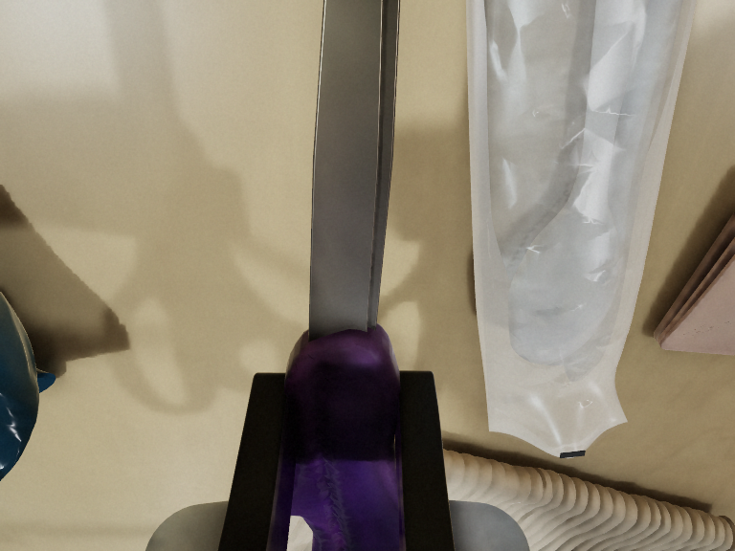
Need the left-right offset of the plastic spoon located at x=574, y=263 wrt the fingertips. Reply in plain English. Maybe 2.4in right.
